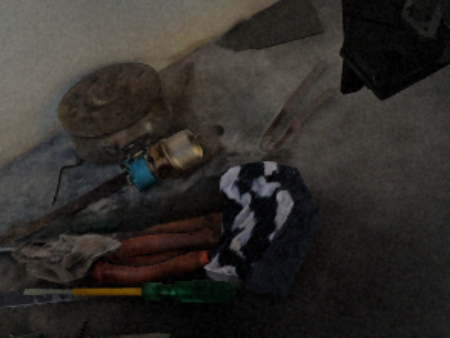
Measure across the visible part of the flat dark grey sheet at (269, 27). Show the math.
True span ≈ 15.4 cm
Opposite edges: (227, 45), (316, 9)
Span in pixels = sqrt((316 - 227)^2 + (45 - 9)^2) = 96 px
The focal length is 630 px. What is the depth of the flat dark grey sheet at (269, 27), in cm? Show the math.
Depth = focal length * true span / span in pixels = 630 * 15.4 / 96 = 101.1 cm
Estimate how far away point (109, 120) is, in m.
0.825
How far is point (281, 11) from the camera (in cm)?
103.2
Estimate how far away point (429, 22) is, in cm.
20.4
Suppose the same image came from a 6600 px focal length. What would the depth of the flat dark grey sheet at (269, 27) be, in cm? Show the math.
Depth = focal length * true span / span in pixels = 6600 * 15.4 / 96 = 1058.8 cm
